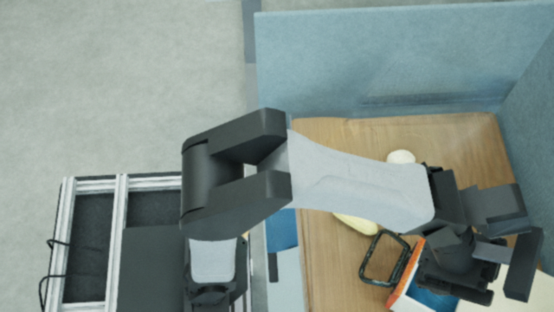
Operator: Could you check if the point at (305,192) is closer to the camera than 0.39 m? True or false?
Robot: False
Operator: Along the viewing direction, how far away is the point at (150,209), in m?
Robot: 0.98
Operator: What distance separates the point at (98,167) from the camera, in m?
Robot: 1.74
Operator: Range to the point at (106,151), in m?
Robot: 1.76
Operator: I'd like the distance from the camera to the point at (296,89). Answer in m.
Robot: 1.07
